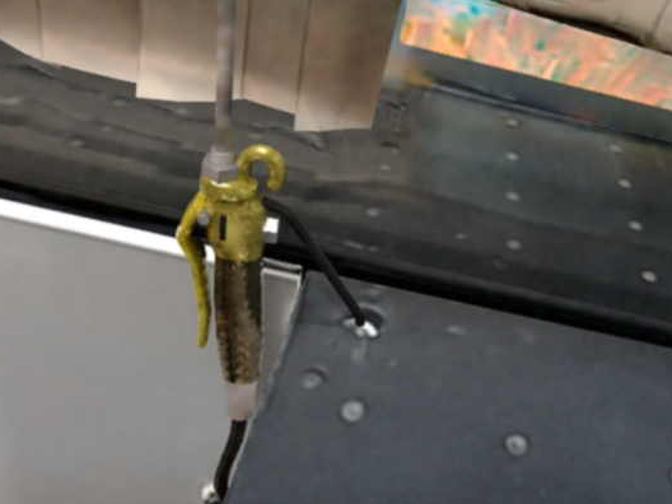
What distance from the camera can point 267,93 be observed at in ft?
1.25

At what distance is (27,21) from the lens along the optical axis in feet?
1.30

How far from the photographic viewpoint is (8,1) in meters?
0.39

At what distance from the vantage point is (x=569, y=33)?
1.619 feet

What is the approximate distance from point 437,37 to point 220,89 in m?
0.29

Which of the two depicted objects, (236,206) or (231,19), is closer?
(231,19)

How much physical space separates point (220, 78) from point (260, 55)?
0.11 m

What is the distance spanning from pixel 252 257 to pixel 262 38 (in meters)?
0.12

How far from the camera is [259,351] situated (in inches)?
13.59

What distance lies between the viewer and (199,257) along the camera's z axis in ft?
1.03

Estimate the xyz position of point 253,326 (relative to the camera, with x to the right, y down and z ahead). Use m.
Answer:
(-0.036, 0.034, 0.333)

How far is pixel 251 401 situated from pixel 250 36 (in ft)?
0.60

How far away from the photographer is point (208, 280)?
1.079ft

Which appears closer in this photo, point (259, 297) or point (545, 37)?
point (259, 297)

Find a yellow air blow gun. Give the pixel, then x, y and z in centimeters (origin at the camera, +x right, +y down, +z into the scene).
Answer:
[233, 200], at (-4.0, -2.0, 29.1)

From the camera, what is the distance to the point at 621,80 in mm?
505

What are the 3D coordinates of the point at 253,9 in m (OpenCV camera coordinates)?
(-0.039, -0.118, 0.357)

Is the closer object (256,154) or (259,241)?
(256,154)
